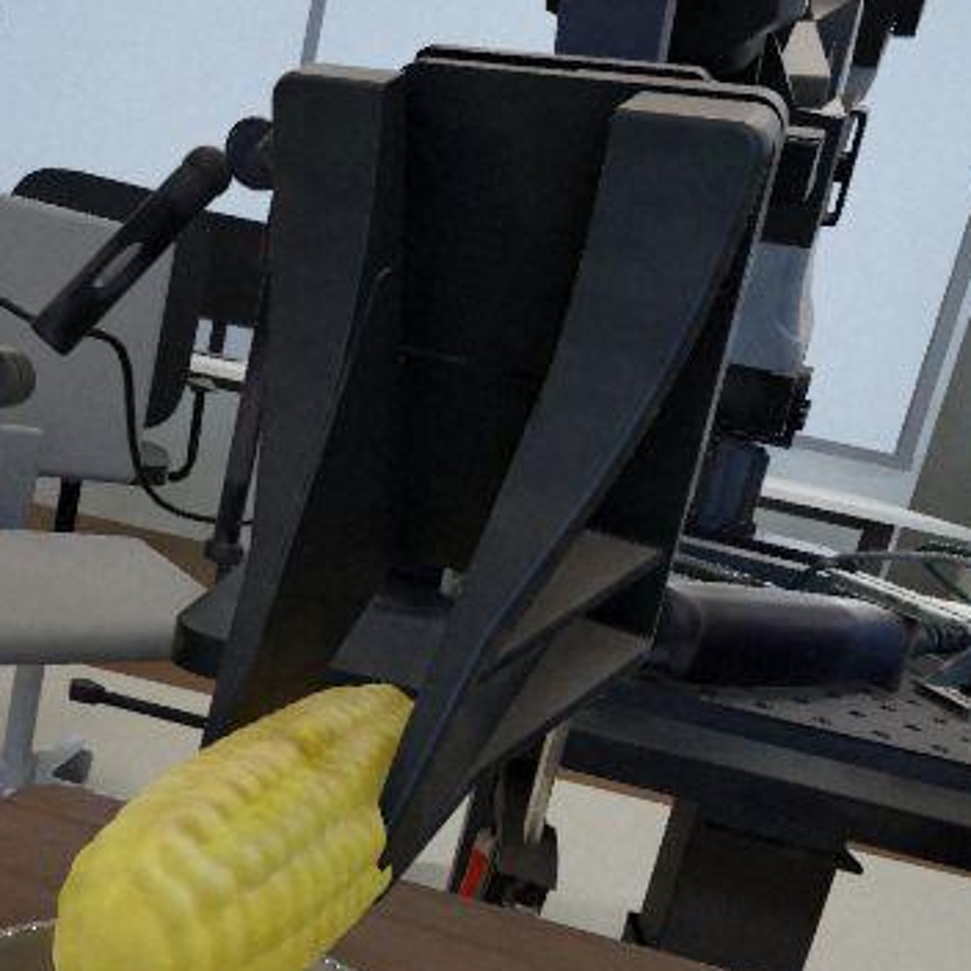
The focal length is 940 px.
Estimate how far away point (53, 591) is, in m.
1.228
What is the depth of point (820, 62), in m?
0.264
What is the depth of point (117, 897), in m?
0.104
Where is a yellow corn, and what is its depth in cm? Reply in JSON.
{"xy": [147, 889], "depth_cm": 10.5}
